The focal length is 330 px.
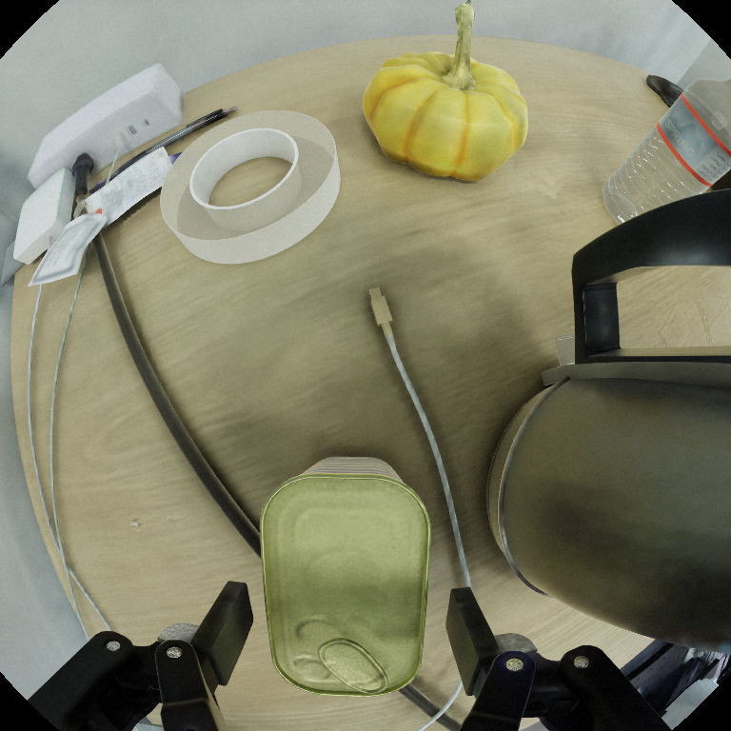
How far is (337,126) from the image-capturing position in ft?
0.747

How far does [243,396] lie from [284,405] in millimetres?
26

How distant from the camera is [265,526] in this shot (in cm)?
9.8

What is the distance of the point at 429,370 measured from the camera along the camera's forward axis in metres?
0.191

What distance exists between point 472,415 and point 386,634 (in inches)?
5.09

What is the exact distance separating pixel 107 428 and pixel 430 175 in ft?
0.997

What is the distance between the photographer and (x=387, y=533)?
9.9 centimetres

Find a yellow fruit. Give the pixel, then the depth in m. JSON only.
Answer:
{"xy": [439, 116], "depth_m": 0.158}

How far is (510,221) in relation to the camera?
21.1cm

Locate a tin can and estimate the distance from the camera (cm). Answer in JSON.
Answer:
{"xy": [337, 466], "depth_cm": 13.0}

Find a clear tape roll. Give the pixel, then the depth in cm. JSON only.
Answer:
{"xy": [265, 219], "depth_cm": 17.6}

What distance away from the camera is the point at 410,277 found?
201 millimetres

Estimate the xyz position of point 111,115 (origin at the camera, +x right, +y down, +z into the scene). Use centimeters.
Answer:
(-23.9, -23.5, 17.8)

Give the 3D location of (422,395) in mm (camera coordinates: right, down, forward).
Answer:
(33, 17, 188)

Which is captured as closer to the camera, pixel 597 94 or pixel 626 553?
pixel 626 553

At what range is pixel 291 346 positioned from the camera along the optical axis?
193mm

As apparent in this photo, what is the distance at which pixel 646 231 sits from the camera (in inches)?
3.29

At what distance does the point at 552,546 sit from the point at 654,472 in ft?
0.179

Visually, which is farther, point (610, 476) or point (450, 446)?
point (450, 446)

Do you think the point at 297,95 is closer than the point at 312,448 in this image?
No
